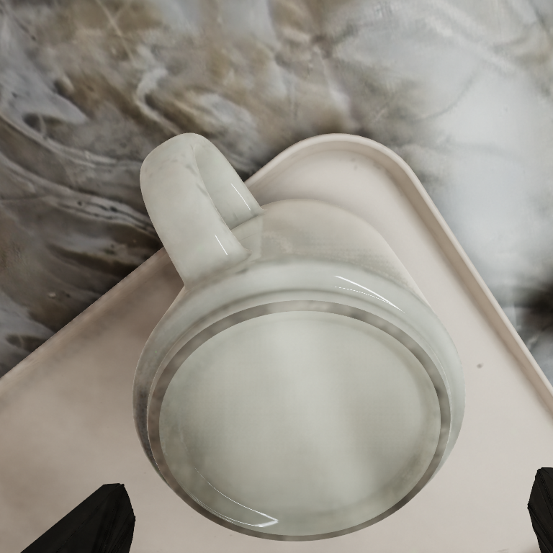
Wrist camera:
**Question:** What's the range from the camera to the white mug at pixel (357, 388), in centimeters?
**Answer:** 9.6 centimeters.

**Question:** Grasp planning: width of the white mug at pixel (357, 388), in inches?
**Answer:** 2.7 inches.

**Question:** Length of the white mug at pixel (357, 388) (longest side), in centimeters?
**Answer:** 10.1 centimeters.

